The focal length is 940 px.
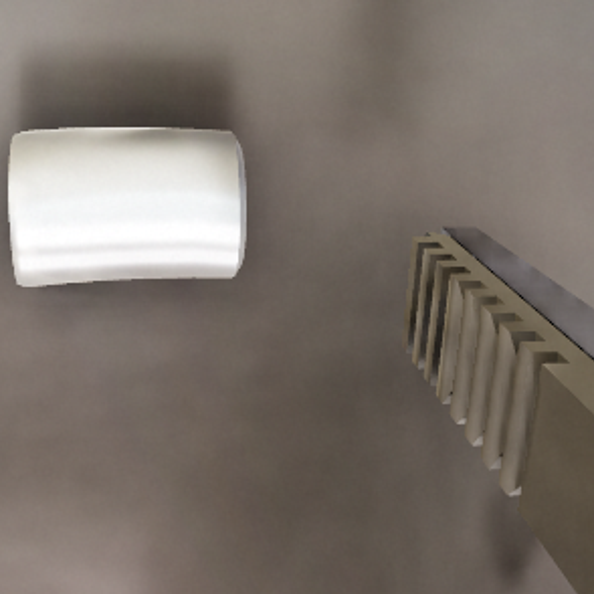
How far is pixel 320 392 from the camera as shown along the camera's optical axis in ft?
0.450

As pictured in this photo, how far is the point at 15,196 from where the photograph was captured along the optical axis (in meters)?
0.108

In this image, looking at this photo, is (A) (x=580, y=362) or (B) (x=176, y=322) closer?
(A) (x=580, y=362)

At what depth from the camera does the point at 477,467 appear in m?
0.143

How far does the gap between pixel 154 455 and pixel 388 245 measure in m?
0.045

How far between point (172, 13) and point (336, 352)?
0.052m

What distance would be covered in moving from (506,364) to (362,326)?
6.2 cm

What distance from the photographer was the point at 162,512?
0.135m

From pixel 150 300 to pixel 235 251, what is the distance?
0.070 feet

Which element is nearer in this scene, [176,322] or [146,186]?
[146,186]

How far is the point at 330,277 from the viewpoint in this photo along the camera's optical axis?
5.32 inches

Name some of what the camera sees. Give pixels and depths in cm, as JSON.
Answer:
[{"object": "silver metal cylinder", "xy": [118, 203], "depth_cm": 11.0}]

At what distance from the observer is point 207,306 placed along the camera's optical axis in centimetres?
13.3

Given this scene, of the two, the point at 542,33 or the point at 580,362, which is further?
the point at 542,33

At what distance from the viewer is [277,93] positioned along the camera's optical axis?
0.131m

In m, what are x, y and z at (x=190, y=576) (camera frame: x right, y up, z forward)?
(-0.016, -0.042, 0.137)

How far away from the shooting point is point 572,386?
0.214ft

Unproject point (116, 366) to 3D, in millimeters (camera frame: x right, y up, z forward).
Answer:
(-26, -10, 131)
